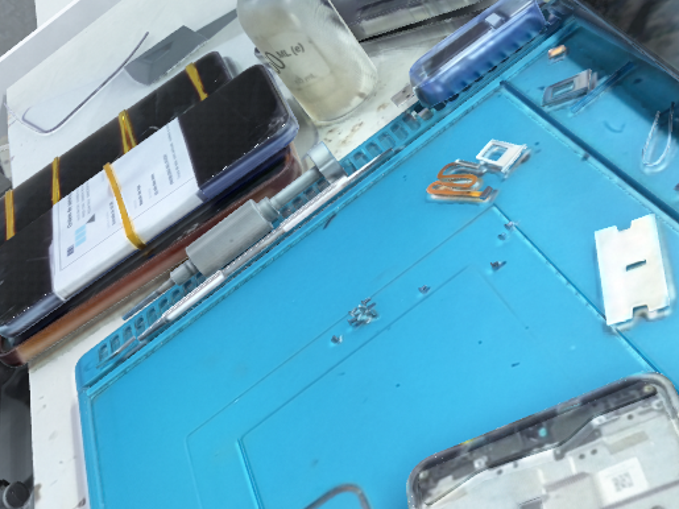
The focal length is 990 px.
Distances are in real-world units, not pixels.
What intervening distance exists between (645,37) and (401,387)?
14.9 cm

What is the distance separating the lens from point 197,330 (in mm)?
410

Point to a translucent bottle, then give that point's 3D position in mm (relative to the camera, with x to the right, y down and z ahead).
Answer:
(305, 23), at (-15, -101, 432)

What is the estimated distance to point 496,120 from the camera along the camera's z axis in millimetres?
391

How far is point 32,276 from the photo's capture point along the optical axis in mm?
471

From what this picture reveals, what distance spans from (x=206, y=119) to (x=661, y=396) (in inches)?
11.61

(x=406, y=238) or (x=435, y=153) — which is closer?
(x=406, y=238)

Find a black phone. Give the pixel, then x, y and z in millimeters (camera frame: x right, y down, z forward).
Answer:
[21, 273], at (-151, 9, 479)

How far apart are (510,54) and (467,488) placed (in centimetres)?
21.6

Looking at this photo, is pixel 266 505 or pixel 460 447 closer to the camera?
pixel 460 447

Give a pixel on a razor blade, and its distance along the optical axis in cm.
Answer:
(630,247), 29.6 cm

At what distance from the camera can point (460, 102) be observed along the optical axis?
1.352 ft

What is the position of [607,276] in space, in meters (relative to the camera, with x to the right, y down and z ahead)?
(0.080, 0.007, 0.293)

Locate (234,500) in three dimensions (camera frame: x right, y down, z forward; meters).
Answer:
(-0.034, 0.081, 0.326)

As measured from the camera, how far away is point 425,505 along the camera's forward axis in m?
0.263

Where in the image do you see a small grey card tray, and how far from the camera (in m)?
(580, 82), 0.369 m

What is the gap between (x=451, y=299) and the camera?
0.332 metres

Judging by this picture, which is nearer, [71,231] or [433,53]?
[433,53]

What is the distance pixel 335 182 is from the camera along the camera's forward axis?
0.412 meters

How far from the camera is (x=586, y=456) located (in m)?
0.248

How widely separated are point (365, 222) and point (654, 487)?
7.39 inches

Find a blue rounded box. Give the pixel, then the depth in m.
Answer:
[446, 78], 0.407 m
